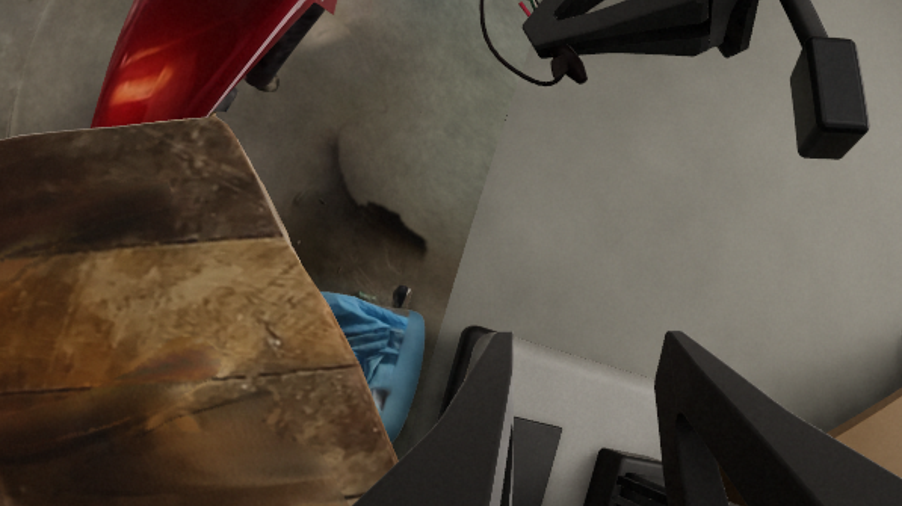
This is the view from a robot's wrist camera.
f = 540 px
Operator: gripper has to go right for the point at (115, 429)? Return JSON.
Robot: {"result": false}
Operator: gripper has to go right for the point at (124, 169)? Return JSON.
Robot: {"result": false}
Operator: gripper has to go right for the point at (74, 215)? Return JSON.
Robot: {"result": false}
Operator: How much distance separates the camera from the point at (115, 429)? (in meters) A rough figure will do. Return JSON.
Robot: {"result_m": 0.13}
